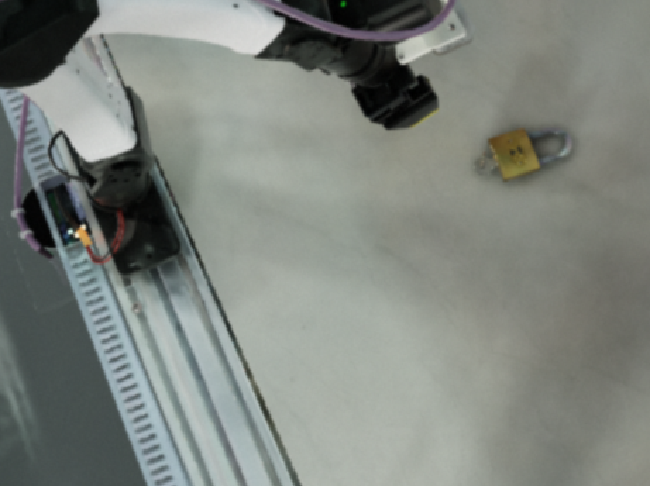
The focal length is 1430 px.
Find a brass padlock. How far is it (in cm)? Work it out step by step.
Location: (512, 148)
Edges: (496, 160), (569, 136)
Size in pixels = √((569 - 496)² + (160 - 136)²) = 77 px
True size ≈ 8.2 cm
Depth = focal length · true size / size in pixels = 1430 · 8.2 / 77 = 152.3 cm
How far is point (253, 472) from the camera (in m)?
1.386
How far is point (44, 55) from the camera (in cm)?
113.5
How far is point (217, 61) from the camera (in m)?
1.565
